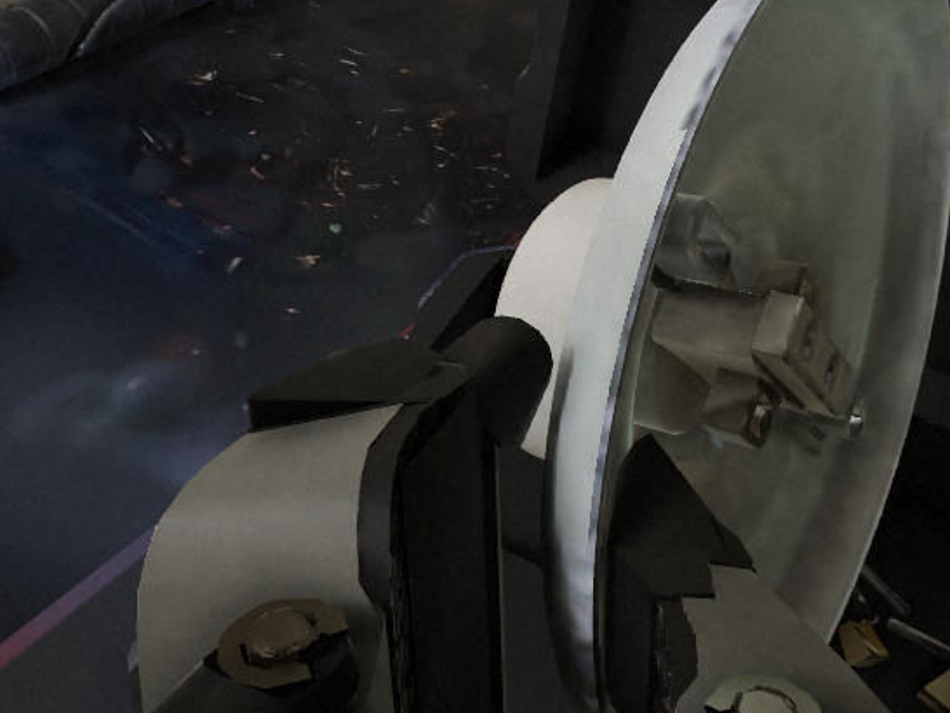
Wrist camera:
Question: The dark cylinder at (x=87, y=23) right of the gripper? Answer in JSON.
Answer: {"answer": false}

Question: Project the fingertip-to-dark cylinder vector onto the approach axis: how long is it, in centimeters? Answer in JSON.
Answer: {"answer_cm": 27.7}

